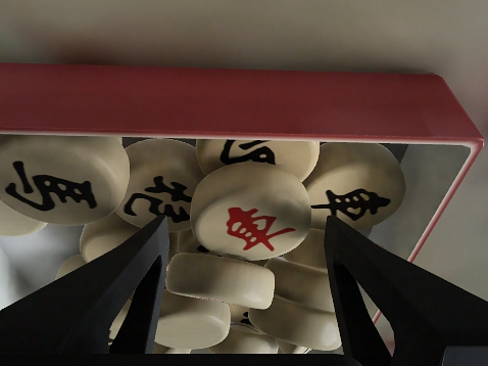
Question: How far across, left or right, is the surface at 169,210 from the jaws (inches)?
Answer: Roughly 1.2 in left.

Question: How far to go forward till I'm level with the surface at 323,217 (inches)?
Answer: Around 0.7 in to go.

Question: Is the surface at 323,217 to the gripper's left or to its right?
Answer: Right.

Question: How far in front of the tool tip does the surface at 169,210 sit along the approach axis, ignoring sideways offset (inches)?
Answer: Close to 0.7 in.

